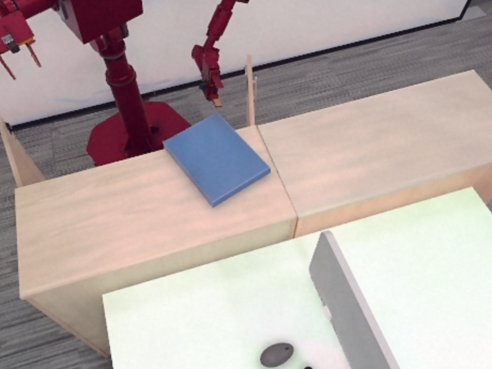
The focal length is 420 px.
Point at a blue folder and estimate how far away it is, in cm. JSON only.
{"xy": [199, 148], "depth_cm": 146.4}
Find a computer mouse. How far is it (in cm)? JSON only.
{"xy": [277, 355], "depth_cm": 123.9}
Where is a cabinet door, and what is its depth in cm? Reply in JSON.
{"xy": [18, 166], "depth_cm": 157.8}
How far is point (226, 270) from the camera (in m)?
1.43
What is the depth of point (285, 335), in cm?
130.6
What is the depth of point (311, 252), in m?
1.45
